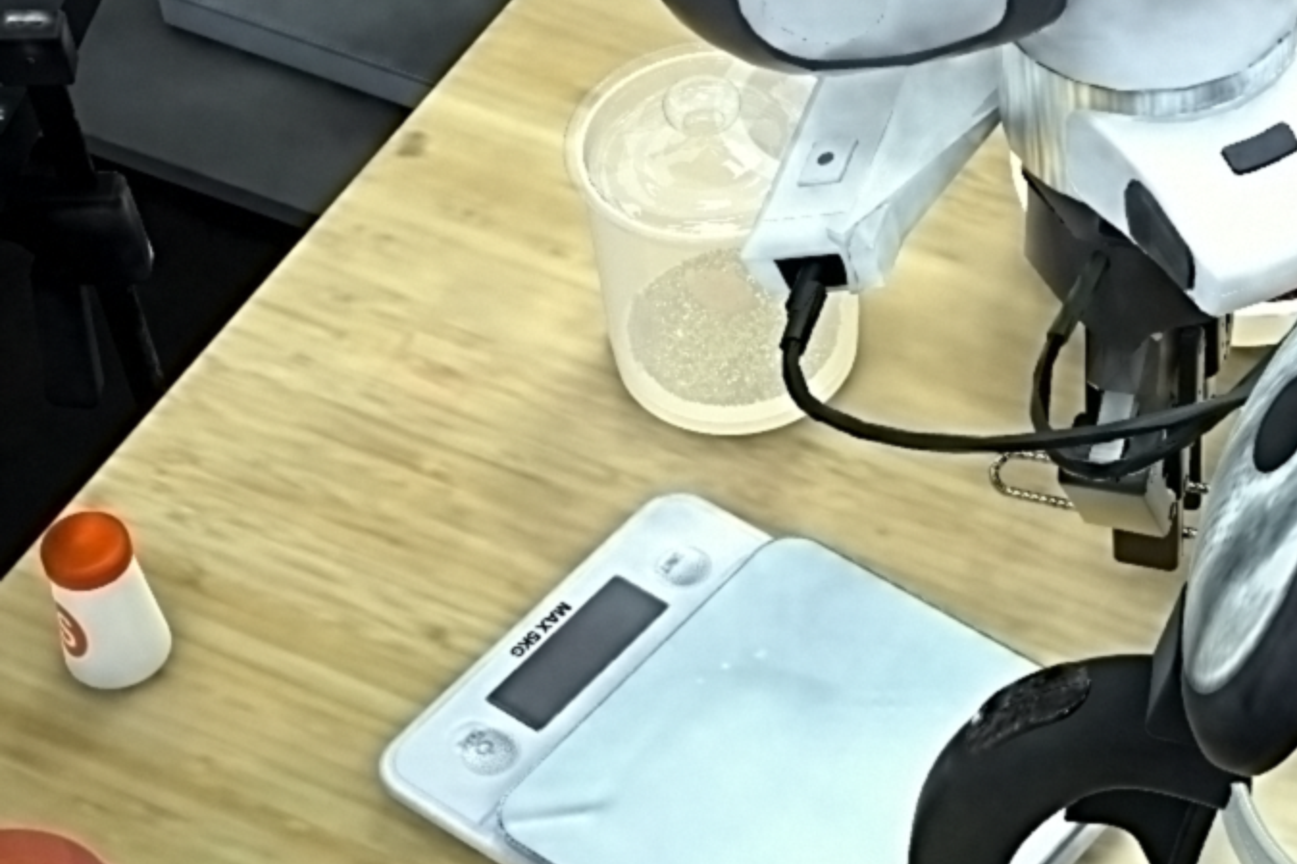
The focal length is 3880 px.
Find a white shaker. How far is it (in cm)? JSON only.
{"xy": [97, 576], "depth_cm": 120.6}
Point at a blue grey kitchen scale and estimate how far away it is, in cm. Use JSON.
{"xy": [764, 736], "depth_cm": 118.7}
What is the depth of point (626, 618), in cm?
123.3
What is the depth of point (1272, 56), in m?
1.056
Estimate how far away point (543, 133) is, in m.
1.403
